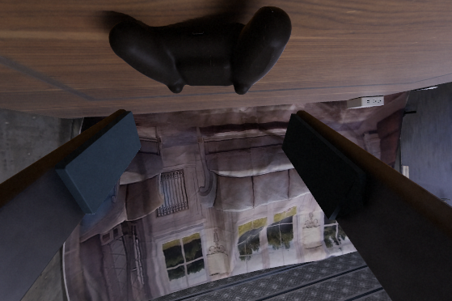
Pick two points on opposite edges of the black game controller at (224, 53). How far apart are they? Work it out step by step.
Physical size ~ 14.5 cm
Endpoints: (127, 63), (285, 47)
Apparent size = sqrt((285 - 127)**2 + (63 - 47)**2) = 159 px
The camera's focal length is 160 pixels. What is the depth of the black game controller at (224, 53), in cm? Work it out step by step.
Distance from the camera = focal length * physical size / apparent size = 160 * 14.5 / 159 = 14.6 cm
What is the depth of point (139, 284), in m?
0.705
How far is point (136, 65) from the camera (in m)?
0.166
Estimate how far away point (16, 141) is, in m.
0.450
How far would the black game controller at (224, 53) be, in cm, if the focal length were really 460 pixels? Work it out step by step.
Distance from the camera = focal length * physical size / apparent size = 460 * 14.5 / 159 = 41.9 cm
